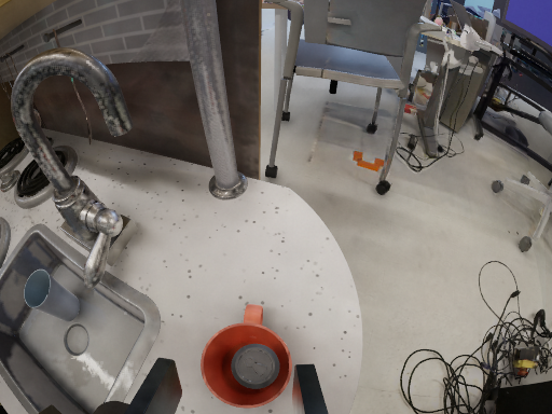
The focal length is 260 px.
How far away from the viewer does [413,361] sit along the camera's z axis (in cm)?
61.8

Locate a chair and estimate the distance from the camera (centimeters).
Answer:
[349,5], 50.3 centimeters

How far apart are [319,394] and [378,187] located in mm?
1046

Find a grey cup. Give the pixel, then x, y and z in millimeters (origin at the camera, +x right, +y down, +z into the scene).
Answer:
(56, 300), at (-243, 107, 201)

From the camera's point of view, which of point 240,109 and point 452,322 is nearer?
point 240,109

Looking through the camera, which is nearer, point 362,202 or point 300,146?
point 362,202

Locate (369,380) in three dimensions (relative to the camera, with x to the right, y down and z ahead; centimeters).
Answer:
(27.3, 49.9, 59.6)

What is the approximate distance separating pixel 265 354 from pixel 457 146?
1717mm

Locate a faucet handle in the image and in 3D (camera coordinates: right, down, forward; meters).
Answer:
(98, 212), at (-0.159, 0.006, 0.194)

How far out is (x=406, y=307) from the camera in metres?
0.73

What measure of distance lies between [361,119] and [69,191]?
1.51 meters

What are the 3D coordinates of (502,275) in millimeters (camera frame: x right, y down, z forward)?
(972, 299, 776)

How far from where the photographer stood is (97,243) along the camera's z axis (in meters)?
0.19

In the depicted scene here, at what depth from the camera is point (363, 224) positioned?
0.94m

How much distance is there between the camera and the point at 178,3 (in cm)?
13.7

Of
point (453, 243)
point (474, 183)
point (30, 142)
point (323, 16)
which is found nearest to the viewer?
point (30, 142)

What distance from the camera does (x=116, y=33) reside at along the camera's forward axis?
0.17m

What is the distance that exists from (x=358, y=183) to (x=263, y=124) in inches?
23.84

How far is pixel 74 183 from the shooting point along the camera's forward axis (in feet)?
0.61

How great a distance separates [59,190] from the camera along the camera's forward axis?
0.561ft
